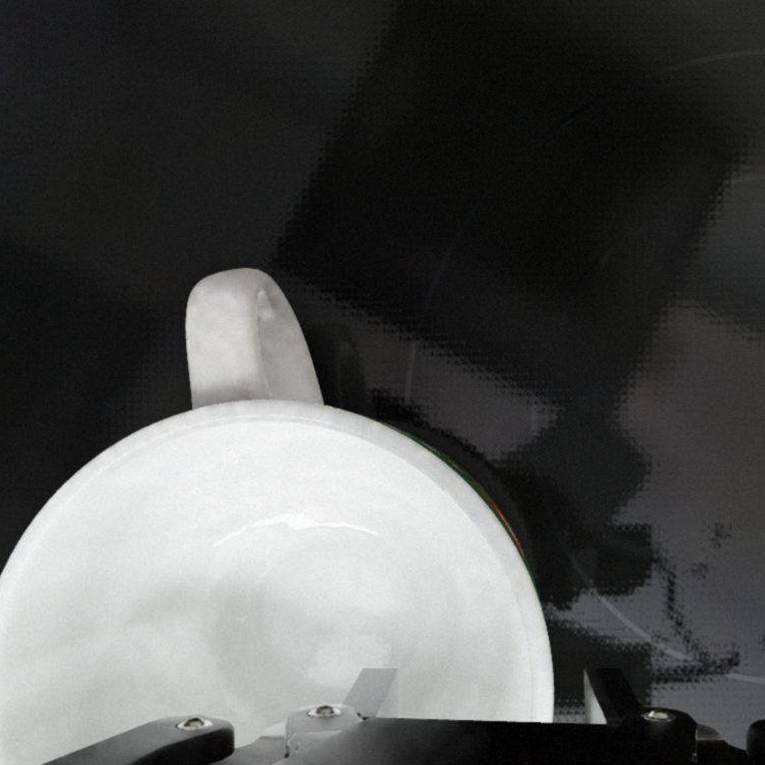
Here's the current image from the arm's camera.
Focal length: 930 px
[request] Compared with the jaws, is the point at (164, 605) on the left or the right?
(A) right (B) left
[reply] B
[request] What's the approach-axis offset to the point at (164, 605) from the fingertips?
(A) 7.3 centimeters (B) 11.2 centimeters
[reply] A
[request] What's the straight-line gap from fingertip to the point at (46, 239)?
(A) 11.6 centimeters (B) 20.7 centimeters
[reply] B
[request] Up or down, in the image from the gripper's camera, to point the fingers at the point at (164, 605)?
(A) down (B) up
[reply] B
